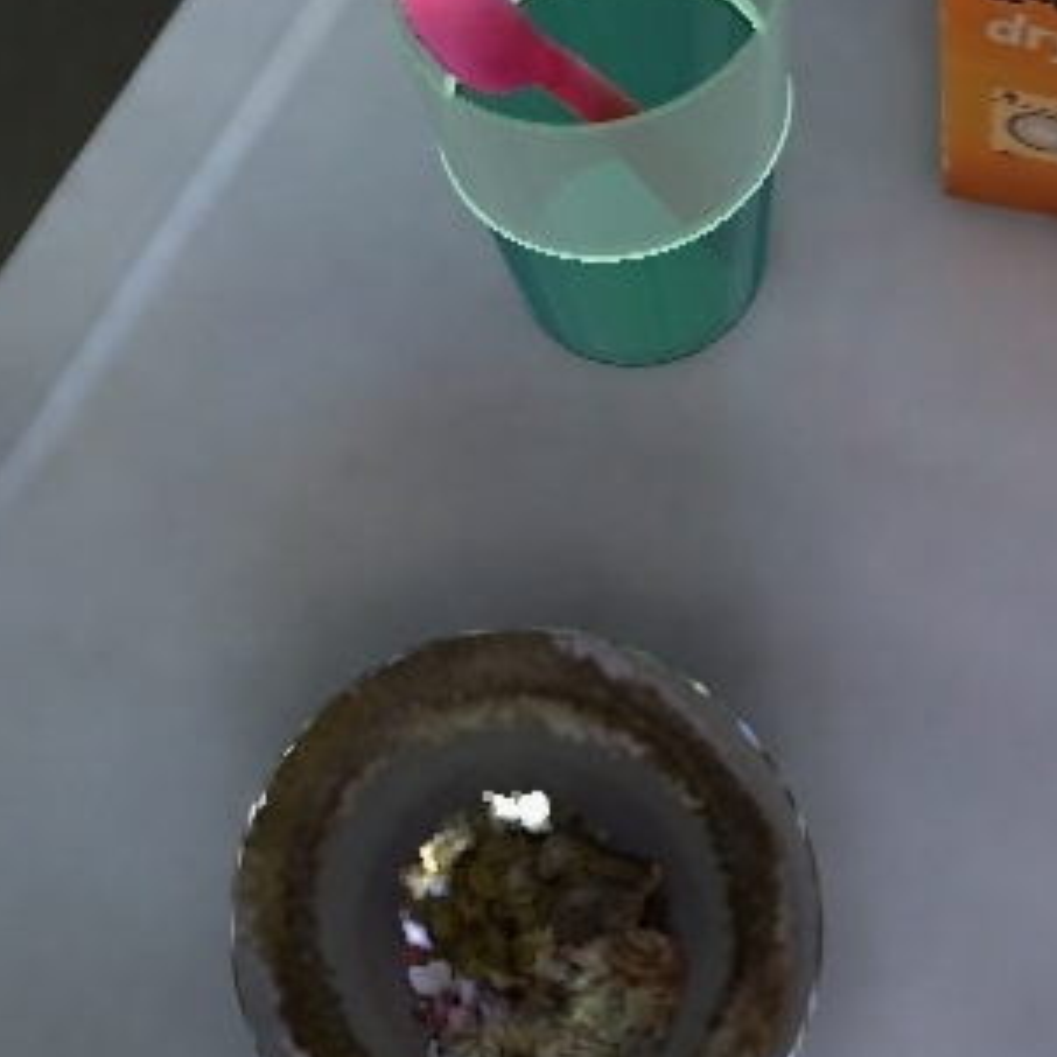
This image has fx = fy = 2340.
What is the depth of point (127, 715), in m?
0.59
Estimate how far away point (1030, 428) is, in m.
0.57
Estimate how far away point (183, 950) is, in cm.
55.9
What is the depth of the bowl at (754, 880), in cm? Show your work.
Real size ≈ 12.5 cm
Opposite edges: (231, 904), (822, 904)
Size in pixels = 822 − 231 = 591 px
Depth = focal length × real size / size in pixels = 2340 × 12.5 / 591 = 49.5 cm
